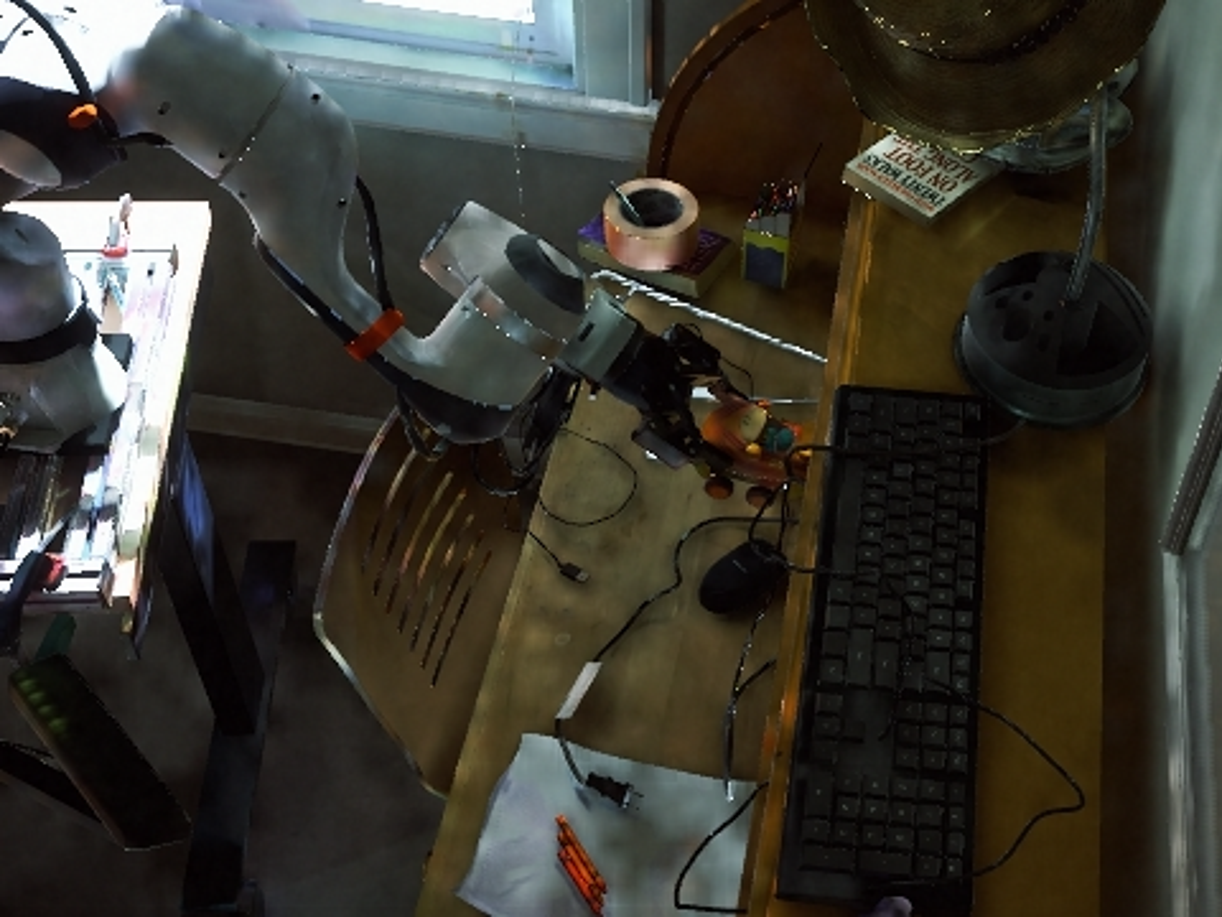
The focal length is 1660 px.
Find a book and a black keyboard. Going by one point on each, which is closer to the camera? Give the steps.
Book: pixel (902, 166), depth ≈ 157.3 cm
Black keyboard: pixel (828, 839), depth ≈ 111.0 cm
Depths: 111.0 < 157.3
Answer: black keyboard
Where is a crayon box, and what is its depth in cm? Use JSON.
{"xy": [780, 238], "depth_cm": 202.3}
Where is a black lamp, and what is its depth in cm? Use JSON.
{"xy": [1024, 347], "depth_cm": 135.5}
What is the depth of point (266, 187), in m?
1.292
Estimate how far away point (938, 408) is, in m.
1.360
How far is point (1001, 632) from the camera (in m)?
1.247
